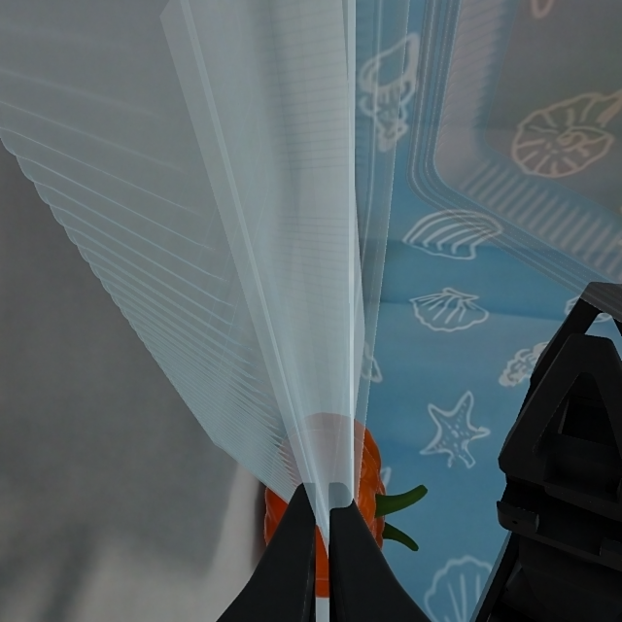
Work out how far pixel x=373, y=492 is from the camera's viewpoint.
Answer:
25.6 cm
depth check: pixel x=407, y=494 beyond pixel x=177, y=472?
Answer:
Yep
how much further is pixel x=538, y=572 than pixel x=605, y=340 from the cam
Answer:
9.1 cm
